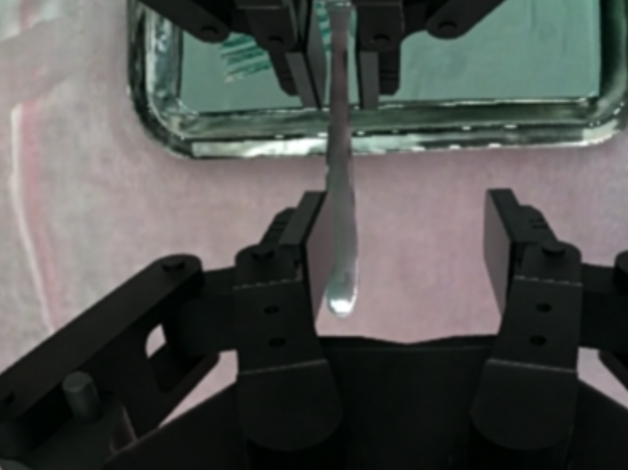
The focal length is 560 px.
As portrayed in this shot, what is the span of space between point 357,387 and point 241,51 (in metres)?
0.220

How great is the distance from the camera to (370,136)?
0.250 metres

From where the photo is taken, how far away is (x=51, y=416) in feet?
0.260

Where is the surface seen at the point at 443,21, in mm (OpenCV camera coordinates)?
(33, -56, 136)

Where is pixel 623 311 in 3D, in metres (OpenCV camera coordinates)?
(0.061, 0.016, 0.099)

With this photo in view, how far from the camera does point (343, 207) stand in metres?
0.202

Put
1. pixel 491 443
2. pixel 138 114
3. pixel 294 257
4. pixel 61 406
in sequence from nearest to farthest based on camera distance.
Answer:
pixel 491 443 → pixel 61 406 → pixel 294 257 → pixel 138 114

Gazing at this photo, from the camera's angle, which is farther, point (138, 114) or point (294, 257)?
point (138, 114)

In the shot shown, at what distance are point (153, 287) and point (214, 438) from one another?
4.4cm

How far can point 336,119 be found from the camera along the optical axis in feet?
0.645

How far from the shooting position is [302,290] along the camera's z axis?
93 mm

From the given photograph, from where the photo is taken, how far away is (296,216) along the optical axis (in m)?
0.138

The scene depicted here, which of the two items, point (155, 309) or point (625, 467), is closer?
point (625, 467)

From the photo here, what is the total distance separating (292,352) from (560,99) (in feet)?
0.743

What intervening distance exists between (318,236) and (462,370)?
65 millimetres

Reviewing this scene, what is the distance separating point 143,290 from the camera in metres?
0.106

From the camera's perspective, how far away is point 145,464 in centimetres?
6.7

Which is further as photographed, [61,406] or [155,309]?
[155,309]

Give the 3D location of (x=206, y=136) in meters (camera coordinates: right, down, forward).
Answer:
(-0.053, -0.047, 0.263)

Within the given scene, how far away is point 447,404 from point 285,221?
0.267 ft

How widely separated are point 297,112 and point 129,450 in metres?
0.221

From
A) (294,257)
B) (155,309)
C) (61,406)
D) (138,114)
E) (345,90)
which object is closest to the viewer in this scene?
(61,406)

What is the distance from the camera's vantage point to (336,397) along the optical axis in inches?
2.53
